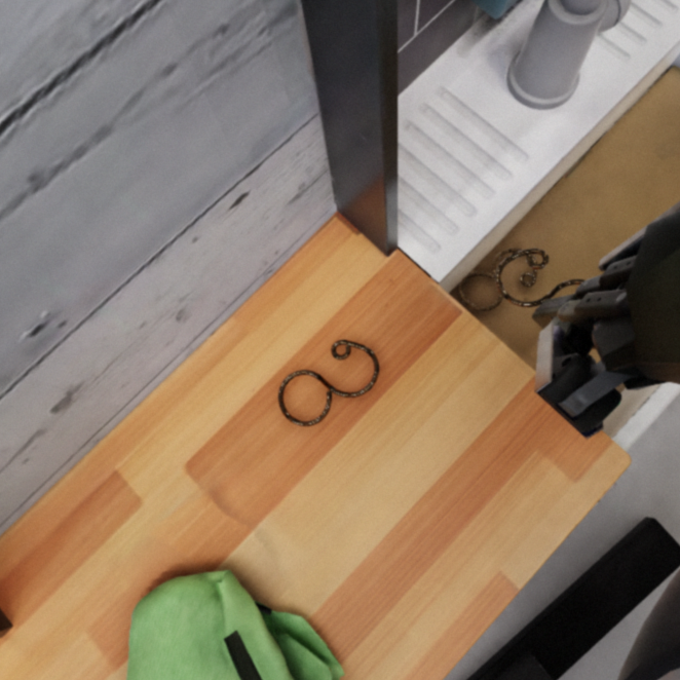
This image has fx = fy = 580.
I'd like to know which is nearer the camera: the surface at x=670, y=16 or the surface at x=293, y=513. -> The surface at x=293, y=513
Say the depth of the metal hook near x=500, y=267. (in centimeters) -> Approx. 35.9 centimeters
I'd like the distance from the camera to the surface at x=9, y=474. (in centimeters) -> Approx. 32.0 centimeters
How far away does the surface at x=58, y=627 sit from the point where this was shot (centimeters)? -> Approx. 35.3 centimeters
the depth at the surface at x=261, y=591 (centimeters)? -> Approx. 35.1 centimeters
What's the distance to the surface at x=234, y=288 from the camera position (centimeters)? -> Approx. 36.3 centimeters
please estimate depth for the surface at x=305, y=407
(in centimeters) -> Approx. 37.3 centimeters
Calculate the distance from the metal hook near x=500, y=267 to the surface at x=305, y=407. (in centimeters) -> Approx. 15.2 centimeters
